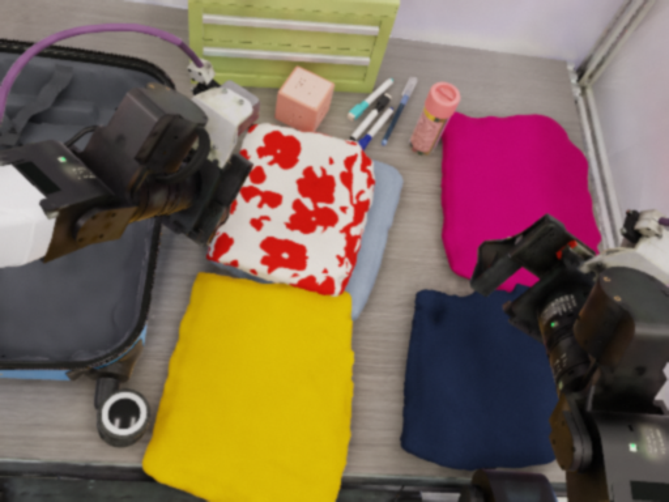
Query: Tell me the distance from the camera to the white pen at (379, 105). Answer in a sentence.
Result: From where the picture was taken, the white pen at (379, 105) is about 1.023 meters away.
Query: Compute the depth of the folded cloth at (285, 426) in camera coordinates. Answer in a sentence.
Result: Looking through the camera, the folded cloth at (285, 426) is about 0.755 meters away.
Query: Camera-to-bottle at (429, 136) range? Answer in a sentence.
Result: From the viewpoint of this photo, the bottle at (429, 136) is 0.959 meters away.
